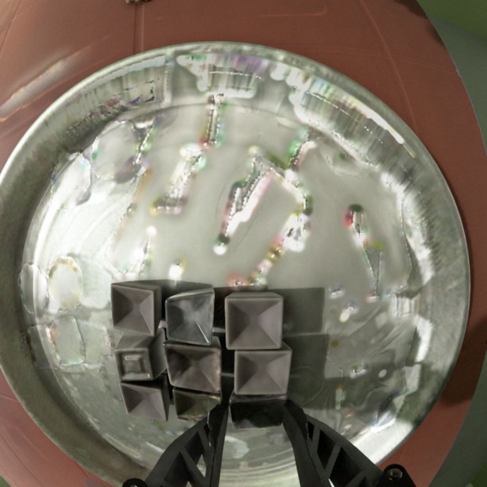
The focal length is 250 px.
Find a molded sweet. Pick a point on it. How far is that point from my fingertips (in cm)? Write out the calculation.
Where the fingertips would meet: at (254, 414), depth ≈ 10.3 cm
Molded sweet: at (251, 331), depth ≈ 10.1 cm
Forward = object depth - fingertip depth = 10.1 - 10.3 = -0.2 cm
Right of the fingertips ≈ -0.2 cm
Down from the fingertips ≈ -4.7 cm
Distance = sqrt(forward^2 + right^2 + down^2) = sqrt((-0.2)^2 + (-0.2)^2 + (-4.7)^2) = 4.7 cm
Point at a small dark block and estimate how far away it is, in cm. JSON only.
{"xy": [253, 417], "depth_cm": 10.5}
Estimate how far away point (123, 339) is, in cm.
10.6
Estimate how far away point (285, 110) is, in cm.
10.5
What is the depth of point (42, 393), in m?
0.113
